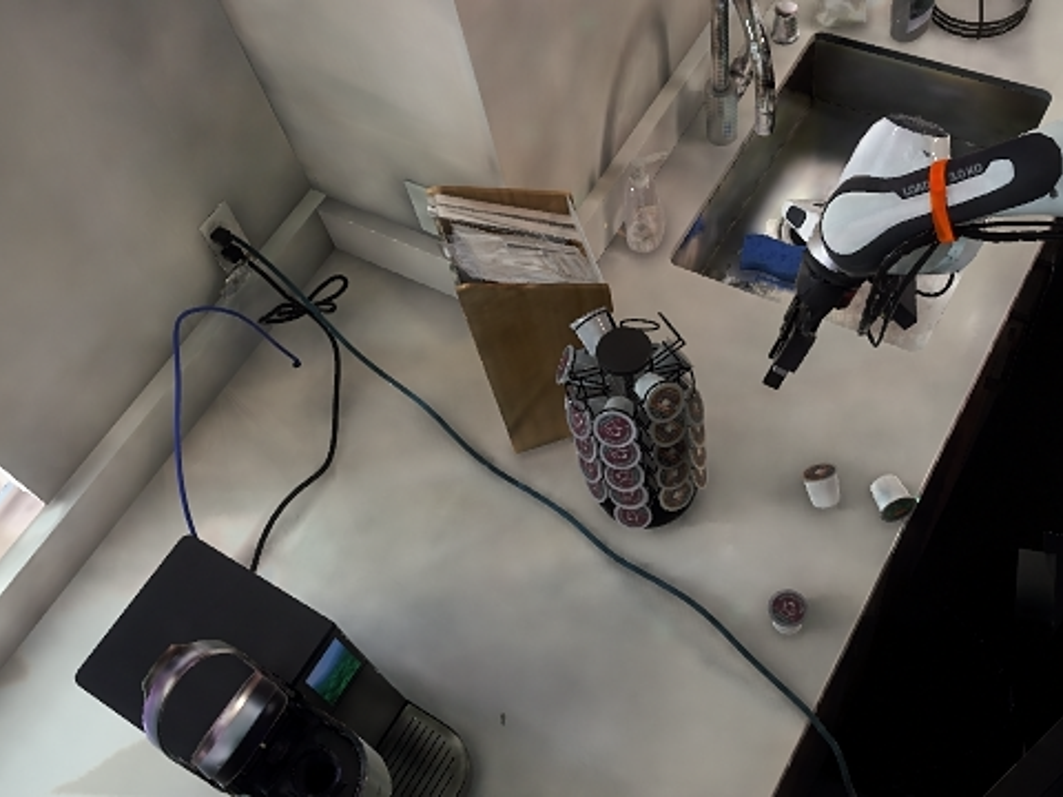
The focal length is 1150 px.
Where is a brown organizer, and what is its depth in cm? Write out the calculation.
Position in the image: (521, 364)
Edges: (467, 323), (602, 278)
Apparent span = √((602 - 467)² + (323 - 278)²) = 142 px
True span ≈ 18.4 cm
Depth = focal length × true span / apparent span = 1150 × 18.4 / 142 = 149.0 cm
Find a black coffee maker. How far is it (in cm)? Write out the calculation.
Position in the image: (291, 725)
Edges: (126, 607), (391, 783)
Apparent span = √((391 - 126)² + (783 - 607)²) = 318 px
True span ≈ 35.5 cm
Depth = focal length × true span / apparent span = 1150 × 35.5 / 318 = 128.4 cm
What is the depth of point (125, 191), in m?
1.549
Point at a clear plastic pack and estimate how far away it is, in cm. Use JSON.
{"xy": [510, 260], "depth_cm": 138.4}
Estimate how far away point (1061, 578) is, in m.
2.211
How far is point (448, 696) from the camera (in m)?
1.511
